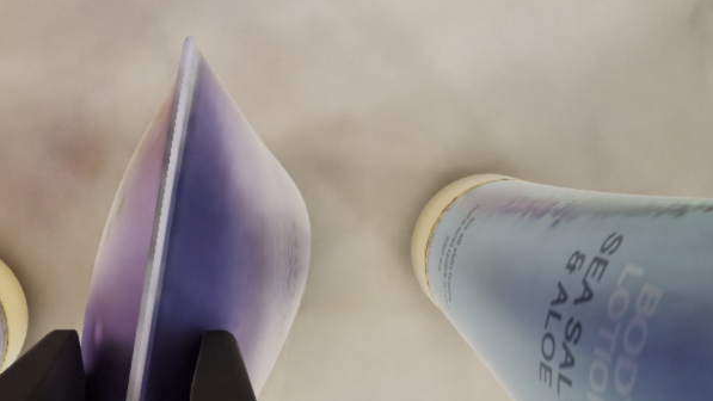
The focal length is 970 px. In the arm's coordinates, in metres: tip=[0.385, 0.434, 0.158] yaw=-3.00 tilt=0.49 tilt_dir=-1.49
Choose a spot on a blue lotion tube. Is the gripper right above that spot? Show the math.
Blue lotion tube: pixel (683, 345)
Spot straight below the gripper: (210, 216)
Gap right in the picture: about 0.077 m
Gap up in the picture: about -0.003 m
Picture right, in the arm's axes = (cos(yaw), sin(yaw)) = (cos(-3.00), sin(-3.00)) = (-0.990, -0.141)
Picture up, in the arm's axes = (-sin(yaw), cos(yaw)) = (0.141, -0.990)
Move = gap right * picture right + gap up * picture up = 0.077 * (-0.990, -0.141) + (-0.003) * (0.141, -0.990) = (-0.077, -0.008) m
New position = tip + move = (0.385, 0.434) + (-0.077, -0.008) = (0.308, 0.426) m
Length of the move = sqrt((-0.077)^2 + (-0.008)^2) = 0.077 m
Lined up (within 0.02 m)? 0.077 >= 0.02, so no
